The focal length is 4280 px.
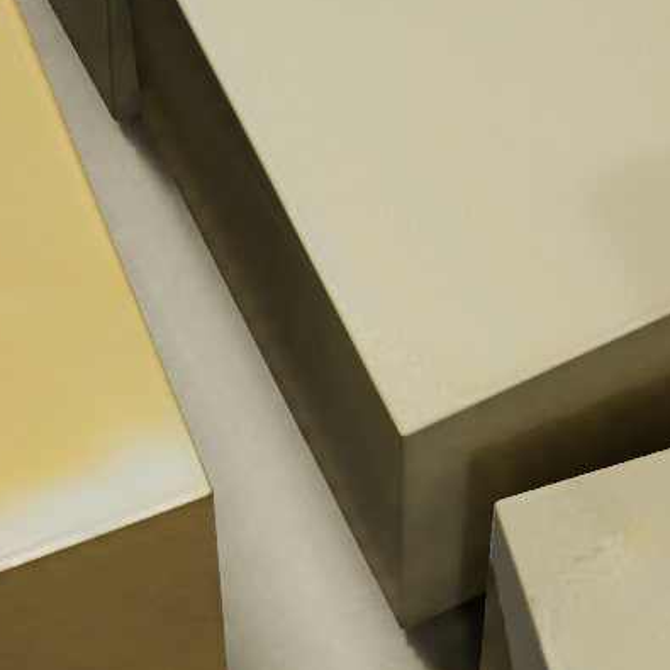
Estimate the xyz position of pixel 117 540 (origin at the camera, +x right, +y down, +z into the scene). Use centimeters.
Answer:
(-7.6, 7.2, 149.8)

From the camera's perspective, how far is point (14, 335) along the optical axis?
1.516 metres

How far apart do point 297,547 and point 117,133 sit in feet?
0.667

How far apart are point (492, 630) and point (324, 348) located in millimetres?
127

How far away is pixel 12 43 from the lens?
5.108 feet

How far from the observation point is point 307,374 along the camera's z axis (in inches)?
66.87

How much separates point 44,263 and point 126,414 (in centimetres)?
6.5

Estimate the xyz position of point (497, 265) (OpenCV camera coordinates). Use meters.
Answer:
(0.059, -0.025, 1.557)

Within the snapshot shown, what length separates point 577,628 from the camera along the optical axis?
1511mm

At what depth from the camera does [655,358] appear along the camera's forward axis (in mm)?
1589

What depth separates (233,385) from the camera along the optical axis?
180.7cm

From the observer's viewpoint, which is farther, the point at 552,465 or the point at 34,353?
the point at 552,465

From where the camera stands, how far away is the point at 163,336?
1815 millimetres

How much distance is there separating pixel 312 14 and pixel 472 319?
0.135 meters

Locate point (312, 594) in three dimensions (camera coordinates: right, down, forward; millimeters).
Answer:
(-9, 108, 1774)

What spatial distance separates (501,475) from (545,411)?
56 millimetres

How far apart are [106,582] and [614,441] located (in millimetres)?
232

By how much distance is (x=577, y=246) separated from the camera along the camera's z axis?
1.559 m

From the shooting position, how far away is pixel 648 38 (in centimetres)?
158.8

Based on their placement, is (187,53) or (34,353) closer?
(34,353)
